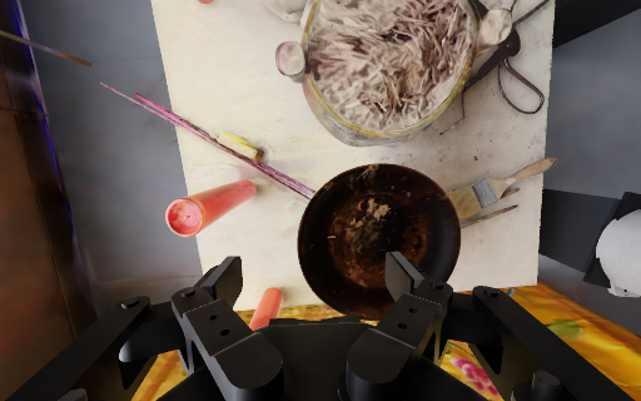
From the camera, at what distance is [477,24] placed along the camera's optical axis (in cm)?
23.2

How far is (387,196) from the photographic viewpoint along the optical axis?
0.289 metres

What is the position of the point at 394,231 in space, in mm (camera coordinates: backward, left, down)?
(-298, -91, 38)

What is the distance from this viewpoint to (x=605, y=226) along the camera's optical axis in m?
0.428

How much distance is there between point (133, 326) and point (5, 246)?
43.60 inches

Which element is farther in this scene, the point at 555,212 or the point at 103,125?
the point at 103,125

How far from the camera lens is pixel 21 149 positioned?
79.4 cm

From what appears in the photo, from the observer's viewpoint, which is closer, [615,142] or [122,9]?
[122,9]

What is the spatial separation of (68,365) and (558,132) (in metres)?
1.284

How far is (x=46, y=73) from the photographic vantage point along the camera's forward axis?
0.851 m

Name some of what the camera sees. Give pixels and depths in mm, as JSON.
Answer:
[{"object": "yellow lighter", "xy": [251, 152], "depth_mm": 394}, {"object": "incense burner", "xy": [344, 59], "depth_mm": 232}, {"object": "red candle", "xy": [229, 196], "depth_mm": 301}, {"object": "paint brush", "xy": [492, 191], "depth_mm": 399}, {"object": "dark metal scissors", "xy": [507, 49], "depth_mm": 367}]

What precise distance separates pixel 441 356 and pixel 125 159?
3.709ft

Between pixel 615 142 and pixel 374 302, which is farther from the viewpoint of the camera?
pixel 615 142

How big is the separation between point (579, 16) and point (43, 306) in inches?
72.37

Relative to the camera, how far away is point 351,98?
0.248 metres

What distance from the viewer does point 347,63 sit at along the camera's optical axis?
0.760 ft

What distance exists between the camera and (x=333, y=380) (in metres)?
0.059

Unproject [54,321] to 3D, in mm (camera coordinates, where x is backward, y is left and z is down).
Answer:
(-847, 928, 421)
